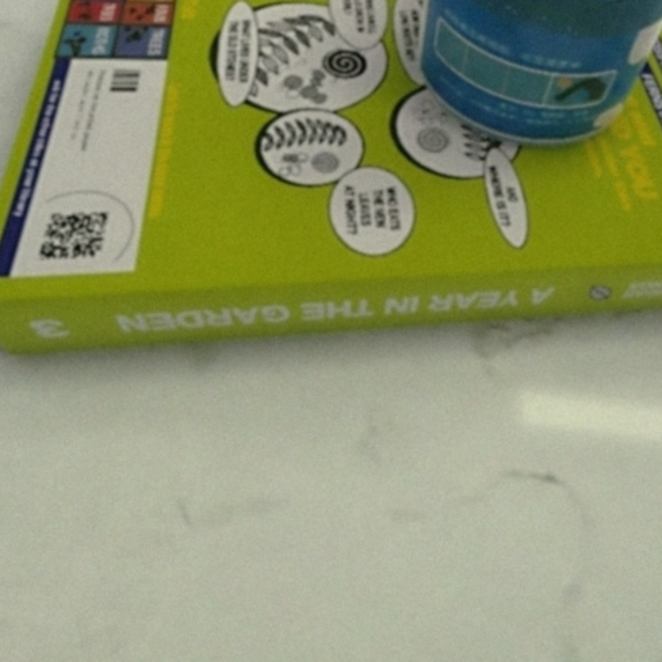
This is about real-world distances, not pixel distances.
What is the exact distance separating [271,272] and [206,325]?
0.023 m

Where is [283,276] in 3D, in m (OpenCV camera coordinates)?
(-0.010, -0.013, 0.148)

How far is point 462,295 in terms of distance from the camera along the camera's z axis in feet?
0.510

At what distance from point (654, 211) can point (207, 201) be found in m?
0.114

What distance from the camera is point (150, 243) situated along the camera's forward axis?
0.500ft

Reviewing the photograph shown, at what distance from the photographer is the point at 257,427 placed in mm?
161

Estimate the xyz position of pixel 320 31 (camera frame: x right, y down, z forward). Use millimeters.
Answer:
(-4, -91, 184)

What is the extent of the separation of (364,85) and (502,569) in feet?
0.419

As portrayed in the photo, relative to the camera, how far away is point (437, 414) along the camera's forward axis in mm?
160

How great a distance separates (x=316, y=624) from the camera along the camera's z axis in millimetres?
142

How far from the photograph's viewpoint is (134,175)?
0.528ft

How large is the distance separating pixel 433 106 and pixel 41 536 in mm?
135

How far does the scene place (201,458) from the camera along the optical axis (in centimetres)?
15.8

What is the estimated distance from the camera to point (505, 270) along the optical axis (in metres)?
0.147

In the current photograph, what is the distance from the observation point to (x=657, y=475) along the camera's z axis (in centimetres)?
15.0

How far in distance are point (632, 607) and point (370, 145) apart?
12.4cm

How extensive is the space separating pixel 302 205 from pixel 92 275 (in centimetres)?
4.7

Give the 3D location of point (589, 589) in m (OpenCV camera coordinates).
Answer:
(0.057, 0.055, 0.141)
